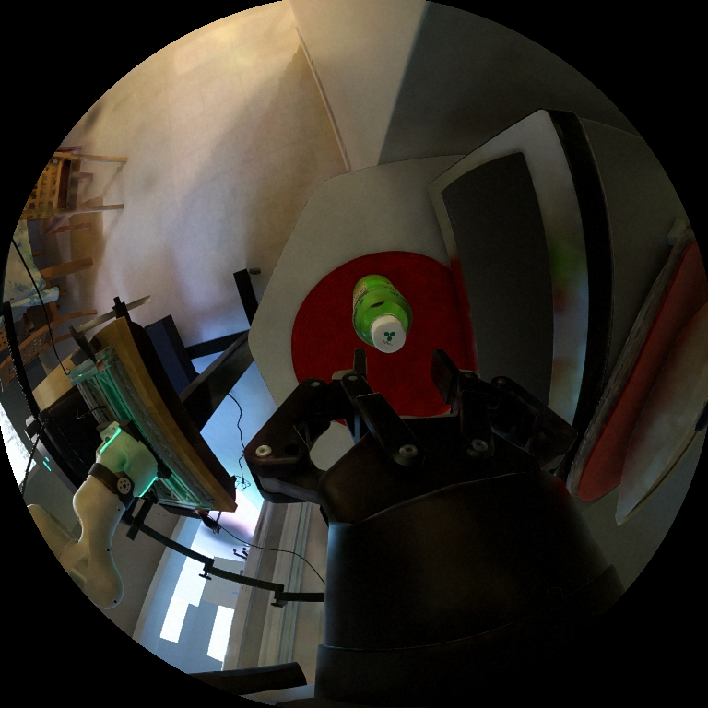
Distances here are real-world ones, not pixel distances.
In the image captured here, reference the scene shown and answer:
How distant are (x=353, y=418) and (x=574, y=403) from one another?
17.9 centimetres

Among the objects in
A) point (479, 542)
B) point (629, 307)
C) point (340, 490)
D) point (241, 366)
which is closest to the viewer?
point (479, 542)

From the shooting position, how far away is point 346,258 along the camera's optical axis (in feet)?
1.258

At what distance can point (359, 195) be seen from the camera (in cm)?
34.0

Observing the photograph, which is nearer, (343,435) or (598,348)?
(598,348)

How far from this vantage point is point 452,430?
0.296ft

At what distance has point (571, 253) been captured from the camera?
10.7cm

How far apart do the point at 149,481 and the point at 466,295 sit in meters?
0.767

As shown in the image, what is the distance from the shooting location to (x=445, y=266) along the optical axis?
382mm

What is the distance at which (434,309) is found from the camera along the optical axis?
0.414 metres

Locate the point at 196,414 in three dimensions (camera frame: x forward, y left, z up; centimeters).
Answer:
(56.8, 42.6, -16.4)

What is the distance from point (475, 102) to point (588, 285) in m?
0.204

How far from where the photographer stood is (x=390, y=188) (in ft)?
1.093

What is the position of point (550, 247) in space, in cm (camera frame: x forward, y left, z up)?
(12.6, -13.9, 7.5)

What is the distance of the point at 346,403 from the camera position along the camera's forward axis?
12.3 centimetres

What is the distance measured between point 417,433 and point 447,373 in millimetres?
61

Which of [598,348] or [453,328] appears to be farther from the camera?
[453,328]
